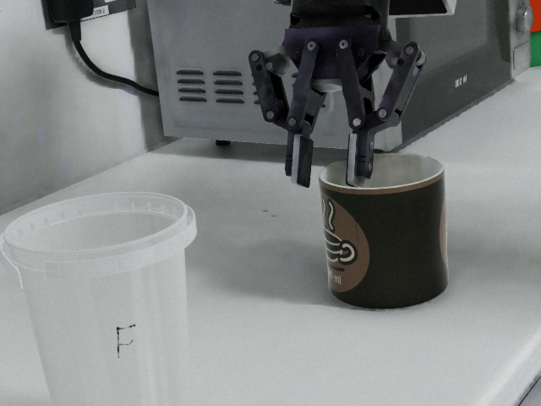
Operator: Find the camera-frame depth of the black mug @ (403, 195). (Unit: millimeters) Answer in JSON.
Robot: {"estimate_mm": 710}
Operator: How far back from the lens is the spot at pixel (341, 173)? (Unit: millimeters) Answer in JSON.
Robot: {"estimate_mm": 784}
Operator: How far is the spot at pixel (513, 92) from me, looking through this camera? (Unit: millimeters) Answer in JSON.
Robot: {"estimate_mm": 1350}
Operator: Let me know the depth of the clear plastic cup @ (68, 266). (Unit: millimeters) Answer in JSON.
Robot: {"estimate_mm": 510}
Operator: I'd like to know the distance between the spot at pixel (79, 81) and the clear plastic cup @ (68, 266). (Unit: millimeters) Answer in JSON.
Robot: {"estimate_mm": 652}
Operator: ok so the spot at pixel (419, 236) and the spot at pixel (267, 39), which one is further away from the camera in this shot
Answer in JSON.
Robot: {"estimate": "spot at pixel (267, 39)"}
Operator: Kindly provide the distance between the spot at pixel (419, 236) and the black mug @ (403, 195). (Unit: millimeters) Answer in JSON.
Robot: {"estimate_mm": 33}
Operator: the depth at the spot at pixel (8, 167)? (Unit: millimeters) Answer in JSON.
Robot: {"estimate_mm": 1058}
